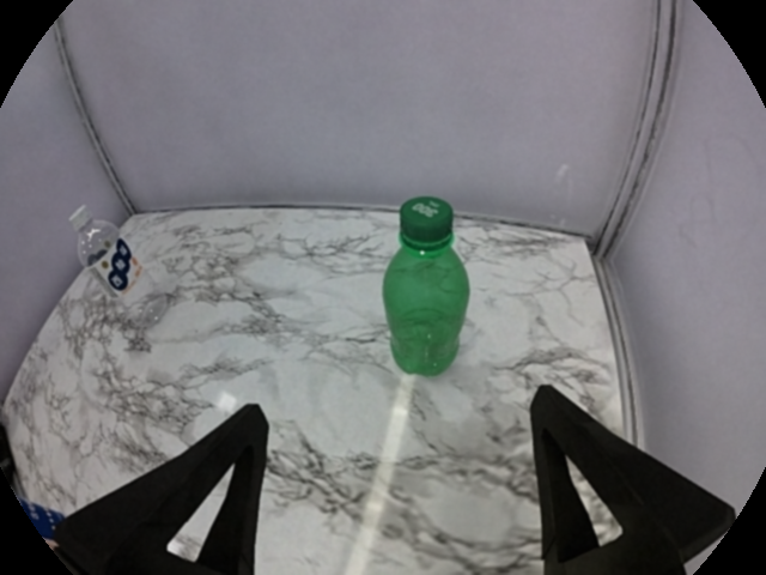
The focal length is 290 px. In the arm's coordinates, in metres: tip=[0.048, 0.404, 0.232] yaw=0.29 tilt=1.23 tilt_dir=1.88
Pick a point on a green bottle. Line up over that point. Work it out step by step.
Green bottle: pixel (429, 290)
Where the gripper would land: (406, 467)
Gap right in the image ≈ 0.022 m
Gap up in the image ≈ 0.083 m
Image right, in the arm's axes = (cos(yaw), sin(yaw)) = (cos(0.29), sin(0.29)) = (0.958, 0.286)
Image up, in the arm's axes = (-sin(yaw), cos(yaw)) = (-0.286, 0.958)
Move = gap right × image right + gap up × image up = 0.022 × (0.958, 0.286) + 0.083 × (-0.286, 0.958) = (-0.003, 0.086) m
Goal = tip + move = (0.048, 0.404) + (-0.003, 0.086) = (0.045, 0.490) m
Distance to move = √((-0.003)² + 0.086²) = 0.086 m
Lined up to begin with (within 0.02 m)? 0.086 ≥ 0.02, so no
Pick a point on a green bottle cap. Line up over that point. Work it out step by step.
Green bottle cap: pixel (436, 222)
Where the gripper would land: (406, 467)
Gap right in the image ≈ 0.027 m
Gap up in the image ≈ 0.093 m
Image right, in the arm's axes = (cos(yaw), sin(yaw)) = (cos(0.29), sin(0.29)) = (0.958, 0.286)
Image up, in the arm's axes = (-sin(yaw), cos(yaw)) = (-0.286, 0.958)
Move = gap right × image right + gap up × image up = 0.027 × (0.958, 0.286) + 0.093 × (-0.286, 0.958) = (-0.001, 0.097) m
Goal = tip + move = (0.048, 0.404) + (-0.001, 0.097) = (0.047, 0.501) m
Distance to move = √((-0.001)² + 0.097²) = 0.097 m
Lined up to begin with (within 0.02 m)? 0.097 ≥ 0.02, so no
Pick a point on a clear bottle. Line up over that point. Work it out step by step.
Clear bottle: pixel (131, 282)
Where the gripper would land: (406, 467)
Gap right in the image ≈ -0.341 m
Gap up in the image ≈ 0.172 m
Image right, in the arm's axes = (cos(yaw), sin(yaw)) = (cos(0.29), sin(0.29)) = (0.958, 0.286)
Image up, in the arm's axes = (-sin(yaw), cos(yaw)) = (-0.286, 0.958)
Move = gap right × image right + gap up × image up = -0.341 × (0.958, 0.286) + 0.172 × (-0.286, 0.958) = (-0.376, 0.067) m
Goal = tip + move = (0.048, 0.404) + (-0.376, 0.067) = (-0.328, 0.471) m
Distance to move = √((-0.376)² + 0.067²) = 0.382 m
Lined up to begin with (within 0.02 m)? 0.382 ≥ 0.02, so no
